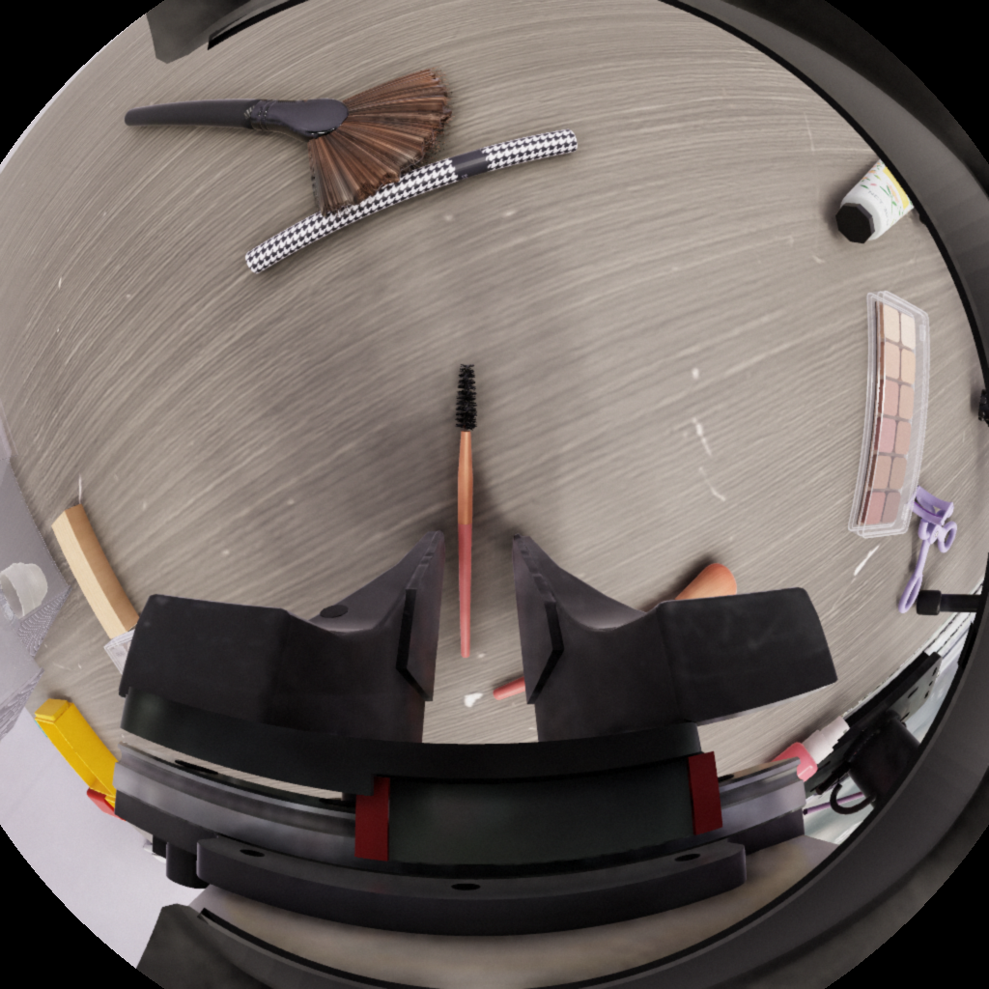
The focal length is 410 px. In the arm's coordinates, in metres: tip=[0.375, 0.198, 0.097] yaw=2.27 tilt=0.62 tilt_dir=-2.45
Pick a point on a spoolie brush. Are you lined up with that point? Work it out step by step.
Spoolie brush: pixel (465, 489)
Going straight down, the gripper lands at: (478, 522)
Gap right in the picture ~ -0.005 m
Gap up in the picture ~ 0.014 m
Picture right, in the arm's axes = (cos(yaw), sin(yaw)) = (cos(2.27), sin(2.27)) = (-0.644, 0.765)
Picture up, in the arm's axes = (-sin(yaw), cos(yaw)) = (-0.765, -0.644)
Move = gap right * picture right + gap up * picture up = -0.005 * (-0.644, 0.765) + 0.014 * (-0.765, -0.644) = (-0.007, -0.013) m
Goal = tip + move = (0.375, 0.198) + (-0.007, -0.013) = (0.368, 0.185) m
Distance to move = sqrt((-0.007)**2 + (-0.013)**2) = 0.015 m
Lined up (within 0.02 m)? 0.015 < 0.02, so yes
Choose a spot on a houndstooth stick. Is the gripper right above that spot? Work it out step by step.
Houndstooth stick: pixel (296, 234)
Going straight down, the gripper lands at: (478, 522)
Gap right in the picture ~ -0.065 m
Gap up in the picture ~ 0.109 m
Picture right, in the arm's axes = (cos(yaw), sin(yaw)) = (cos(2.27), sin(2.27)) = (-0.644, 0.765)
Picture up, in the arm's axes = (-sin(yaw), cos(yaw)) = (-0.765, -0.644)
Move = gap right * picture right + gap up * picture up = -0.065 * (-0.644, 0.765) + 0.109 * (-0.765, -0.644) = (-0.042, -0.120) m
Goal = tip + move = (0.375, 0.198) + (-0.042, -0.120) = (0.333, 0.078) m
Distance to move = sqrt((-0.042)**2 + (-0.120)**2) = 0.127 m
Lined up (within 0.02 m)? 0.127 >= 0.02, so no
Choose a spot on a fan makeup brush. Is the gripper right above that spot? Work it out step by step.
Fan makeup brush: pixel (376, 125)
Going straight down, the gripper lands at: (478, 522)
Gap right in the picture ~ -0.037 m
Gap up in the picture ~ 0.152 m
Picture right, in the arm's axes = (cos(yaw), sin(yaw)) = (cos(2.27), sin(2.27)) = (-0.644, 0.765)
Picture up, in the arm's axes = (-sin(yaw), cos(yaw)) = (-0.765, -0.644)
Move = gap right * picture right + gap up * picture up = -0.037 * (-0.644, 0.765) + 0.152 * (-0.765, -0.644) = (-0.092, -0.126) m
Goal = tip + move = (0.375, 0.198) + (-0.092, -0.126) = (0.283, 0.072) m
Distance to move = sqrt((-0.092)**2 + (-0.126)**2) = 0.156 m
Lined up (within 0.02 m)? 0.156 >= 0.02, so no
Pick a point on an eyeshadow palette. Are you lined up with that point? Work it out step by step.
Eyeshadow palette: pixel (887, 484)
Going straight down, the gripper lands at: (478, 522)
Gap right in the picture ~ 0.206 m
Gap up in the picture ~ 0.019 m
Picture right, in the arm's axes = (cos(yaw), sin(yaw)) = (cos(2.27), sin(2.27)) = (-0.644, 0.765)
Picture up, in the arm's axes = (-sin(yaw), cos(yaw)) = (-0.765, -0.644)
Move = gap right * picture right + gap up * picture up = 0.206 * (-0.644, 0.765) + 0.019 * (-0.765, -0.644) = (-0.147, 0.145) m
Goal = tip + move = (0.375, 0.198) + (-0.147, 0.145) = (0.228, 0.343) m
Distance to move = sqrt((-0.147)**2 + 0.145**2) = 0.206 m
Lined up (within 0.02 m)? 0.206 >= 0.02, so no
